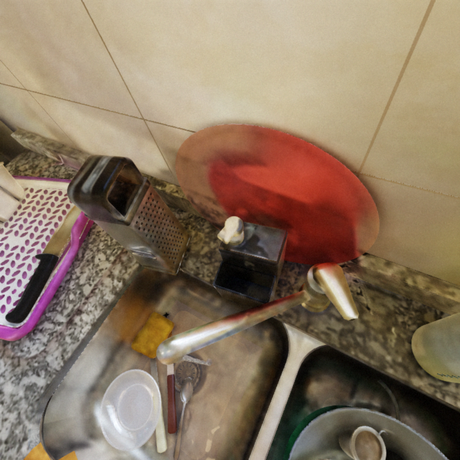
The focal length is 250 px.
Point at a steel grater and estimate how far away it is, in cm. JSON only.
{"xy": [109, 182], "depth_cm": 27.9}
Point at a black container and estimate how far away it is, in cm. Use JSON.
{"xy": [262, 255], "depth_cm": 32.8}
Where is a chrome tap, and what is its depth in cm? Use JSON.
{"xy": [253, 317], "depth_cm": 29.9}
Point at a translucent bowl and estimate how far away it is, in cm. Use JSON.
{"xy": [132, 412], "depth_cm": 48.5}
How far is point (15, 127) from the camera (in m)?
0.710
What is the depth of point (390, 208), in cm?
27.9
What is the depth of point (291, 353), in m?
0.390
